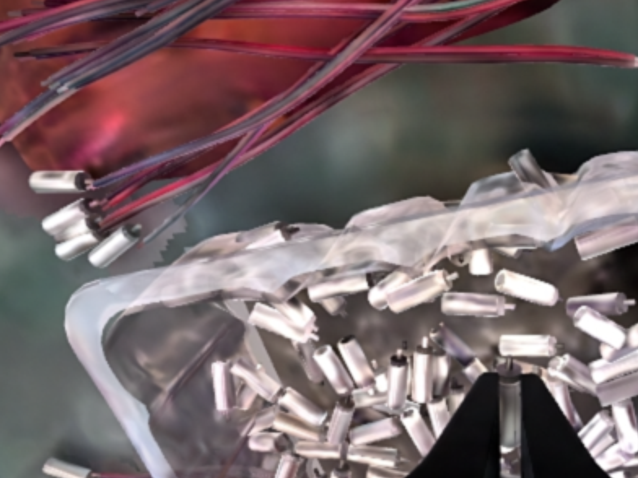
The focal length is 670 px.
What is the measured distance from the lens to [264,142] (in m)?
0.161

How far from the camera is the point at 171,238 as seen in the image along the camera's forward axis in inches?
7.40

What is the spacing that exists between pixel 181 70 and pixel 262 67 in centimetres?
1.9

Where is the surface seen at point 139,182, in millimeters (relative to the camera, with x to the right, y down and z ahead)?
(-41, -14, 177)

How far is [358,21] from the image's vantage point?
0.463ft

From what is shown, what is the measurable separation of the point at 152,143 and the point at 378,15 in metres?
0.070

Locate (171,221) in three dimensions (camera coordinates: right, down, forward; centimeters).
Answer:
(-3.4, -0.5, 18.2)

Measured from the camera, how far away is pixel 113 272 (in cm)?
20.0

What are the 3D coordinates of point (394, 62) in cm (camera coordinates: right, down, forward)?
(1.6, -3.5, 13.2)

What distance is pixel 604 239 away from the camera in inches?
4.89

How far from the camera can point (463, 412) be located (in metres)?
0.092

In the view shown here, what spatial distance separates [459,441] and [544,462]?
1.2cm

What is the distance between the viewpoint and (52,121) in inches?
7.00

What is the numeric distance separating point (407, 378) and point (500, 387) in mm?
67

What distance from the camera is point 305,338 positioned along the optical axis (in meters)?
0.165

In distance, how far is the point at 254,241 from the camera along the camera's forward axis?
0.165 meters
